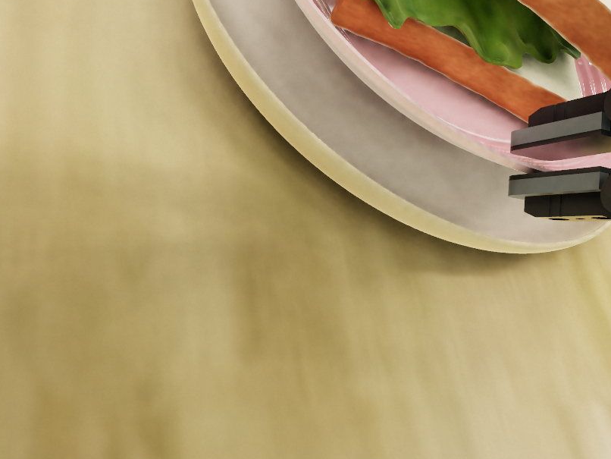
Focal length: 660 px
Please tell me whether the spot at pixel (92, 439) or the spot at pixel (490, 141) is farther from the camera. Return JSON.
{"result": "spot at pixel (490, 141)"}
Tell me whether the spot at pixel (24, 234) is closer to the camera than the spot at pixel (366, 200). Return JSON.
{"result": true}
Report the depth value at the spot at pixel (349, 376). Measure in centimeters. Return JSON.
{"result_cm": 19.4}
